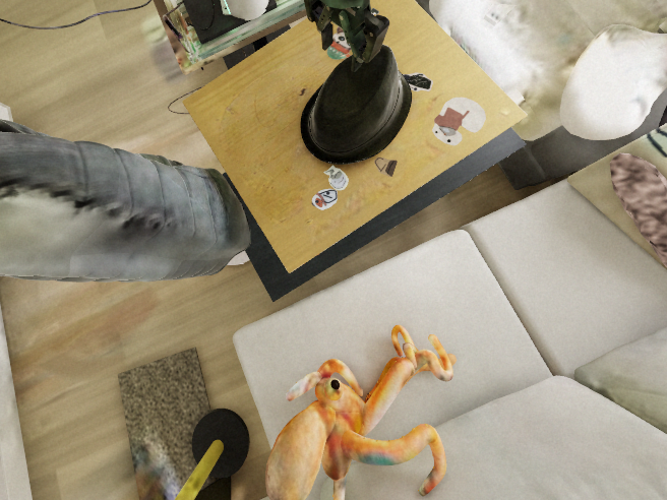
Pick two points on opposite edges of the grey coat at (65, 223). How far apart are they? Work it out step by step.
Physical size ≈ 20.8 cm
Edges: (50, 280), (88, 141)
Size in pixels = √((88 - 50)² + (280 - 141)²) = 144 px
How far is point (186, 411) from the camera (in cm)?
138.9
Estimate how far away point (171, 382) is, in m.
1.42
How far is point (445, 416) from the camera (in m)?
0.91
